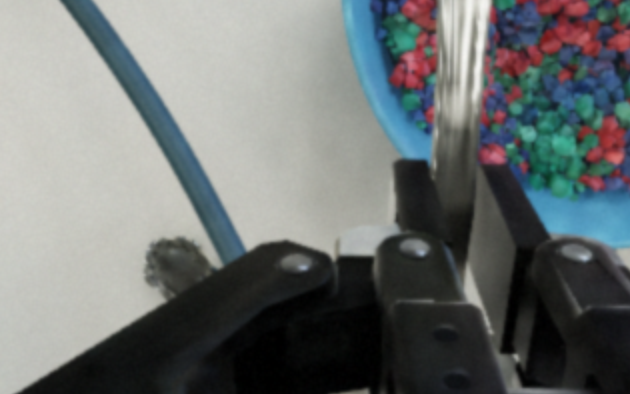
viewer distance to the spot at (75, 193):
0.328 m
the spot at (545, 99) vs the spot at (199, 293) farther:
the spot at (545, 99)
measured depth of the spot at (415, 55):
0.277 m
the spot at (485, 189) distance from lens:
0.161 m
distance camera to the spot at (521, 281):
0.138 m
